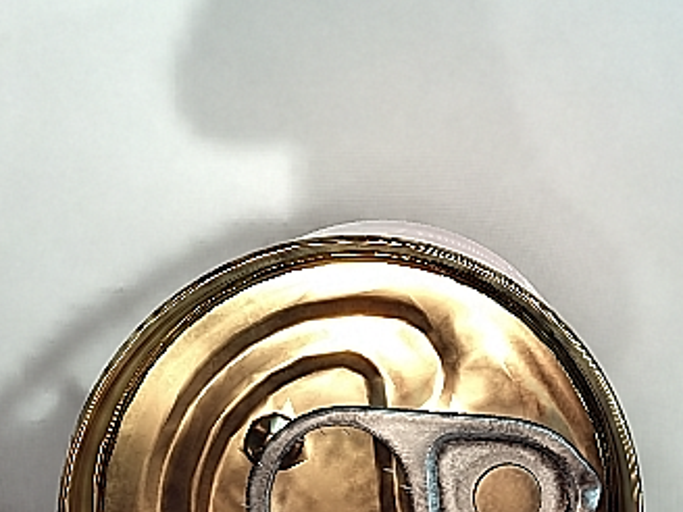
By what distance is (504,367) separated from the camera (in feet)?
0.314

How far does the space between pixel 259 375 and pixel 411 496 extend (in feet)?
0.061

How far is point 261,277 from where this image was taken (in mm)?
98

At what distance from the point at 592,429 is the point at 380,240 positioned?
0.028 m

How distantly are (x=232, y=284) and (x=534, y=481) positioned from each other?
0.114 ft

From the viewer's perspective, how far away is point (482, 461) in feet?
0.316

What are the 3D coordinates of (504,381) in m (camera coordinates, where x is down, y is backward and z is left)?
(0.012, -0.096, -0.016)

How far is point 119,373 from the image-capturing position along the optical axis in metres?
0.097

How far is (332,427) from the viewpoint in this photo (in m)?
0.099

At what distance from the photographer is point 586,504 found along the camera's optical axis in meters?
0.095

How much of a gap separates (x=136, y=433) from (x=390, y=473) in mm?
24

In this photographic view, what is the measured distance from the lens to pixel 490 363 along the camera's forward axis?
9.6 centimetres

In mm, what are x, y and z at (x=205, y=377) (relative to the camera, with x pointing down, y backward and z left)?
(12, -100, 13)

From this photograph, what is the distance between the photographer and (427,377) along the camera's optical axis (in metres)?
0.097

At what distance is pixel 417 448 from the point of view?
0.315 feet

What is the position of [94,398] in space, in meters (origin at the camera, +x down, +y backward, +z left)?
(0.013, -0.096, 0.022)
